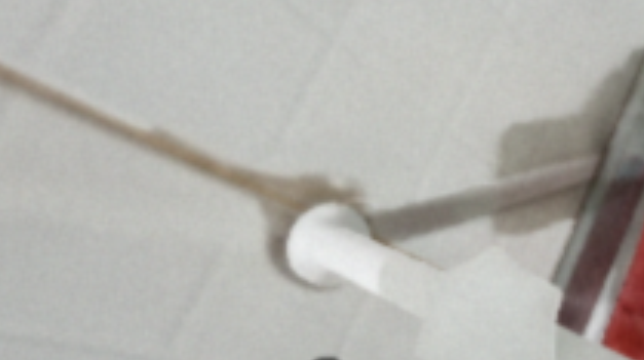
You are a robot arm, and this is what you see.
Operator: Do you think the white wall tap seen at (343, 253) or the white tap knob seen at (476, 327) is closer to the camera?
a) the white tap knob b) the white wall tap
Robot: a
Operator: The spot at (562, 100) — depth?
a) 733 mm b) 283 mm c) 175 mm d) 455 mm
Robot: b
Operator: Say whether the spot at (411, 247) is located less than 100 mm from the camera that shot this.
a) No b) Yes
Robot: a
Operator: Tell me if the spot at (118, 56) is farther away than the spot at (620, 232).
a) No b) Yes
Robot: a
Operator: How far back from the lens is the spot at (285, 290)?
a) 142 mm b) 225 mm c) 90 mm
Robot: b
